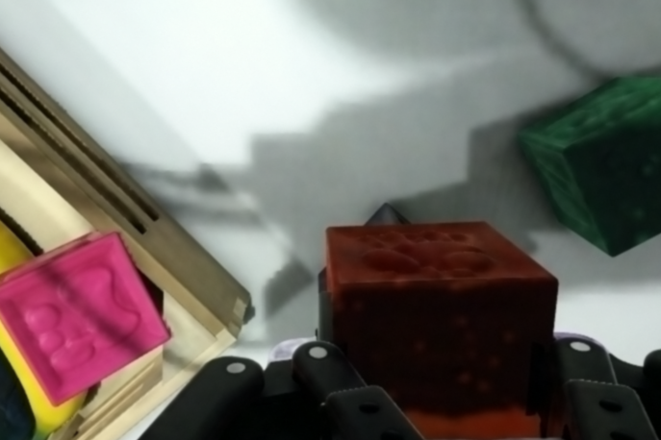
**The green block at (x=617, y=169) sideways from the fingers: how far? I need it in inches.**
3.6 in right

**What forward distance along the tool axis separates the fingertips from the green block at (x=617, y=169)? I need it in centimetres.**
6.1 cm

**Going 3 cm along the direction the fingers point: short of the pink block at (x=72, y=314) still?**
yes

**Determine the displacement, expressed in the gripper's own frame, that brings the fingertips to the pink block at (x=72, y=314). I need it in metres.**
0.130 m left, 0.021 m down and 0.042 m forward

